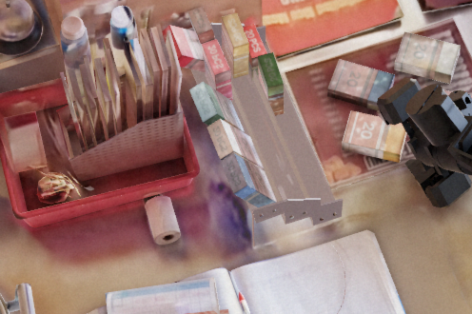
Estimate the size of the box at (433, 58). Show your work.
Actual span: about 8.5 cm
Opposite edges: (398, 50), (455, 64)
Span in the image = sqrt((455 - 398)^2 + (64 - 50)^2) = 59 px
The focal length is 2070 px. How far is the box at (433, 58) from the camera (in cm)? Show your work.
Depth = focal length * actual span / span in the image = 2070 * 8.5 / 59 = 298.2 cm
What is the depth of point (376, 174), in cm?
294.3
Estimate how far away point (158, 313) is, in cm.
279.1
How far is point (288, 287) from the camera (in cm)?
284.3
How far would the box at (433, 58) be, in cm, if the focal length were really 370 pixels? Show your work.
Depth = focal length * actual span / span in the image = 370 * 8.5 / 59 = 53.3 cm
